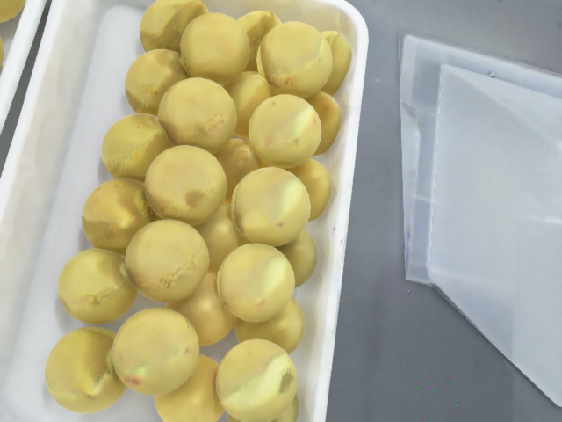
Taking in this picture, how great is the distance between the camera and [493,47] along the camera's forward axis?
1.988ft

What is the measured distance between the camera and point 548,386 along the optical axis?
538 mm

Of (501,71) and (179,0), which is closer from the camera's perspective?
(179,0)

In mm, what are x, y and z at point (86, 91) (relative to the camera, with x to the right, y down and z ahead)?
(-173, -106, 491)

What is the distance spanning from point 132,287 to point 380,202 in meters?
0.25

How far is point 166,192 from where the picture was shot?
1.297 ft

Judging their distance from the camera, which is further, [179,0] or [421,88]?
[421,88]

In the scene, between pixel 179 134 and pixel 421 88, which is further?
pixel 421 88

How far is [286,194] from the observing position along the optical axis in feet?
1.32

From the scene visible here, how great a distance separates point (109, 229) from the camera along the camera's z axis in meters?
0.40

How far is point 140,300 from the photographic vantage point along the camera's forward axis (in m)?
0.47

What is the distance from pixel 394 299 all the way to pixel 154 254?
24.7 cm

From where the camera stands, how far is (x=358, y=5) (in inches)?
22.68

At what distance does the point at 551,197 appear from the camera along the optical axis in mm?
581

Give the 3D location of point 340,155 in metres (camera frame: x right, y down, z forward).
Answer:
(0.050, -0.047, 0.470)

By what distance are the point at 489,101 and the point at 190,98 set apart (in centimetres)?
34.1

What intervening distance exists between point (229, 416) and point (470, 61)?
1.423 feet
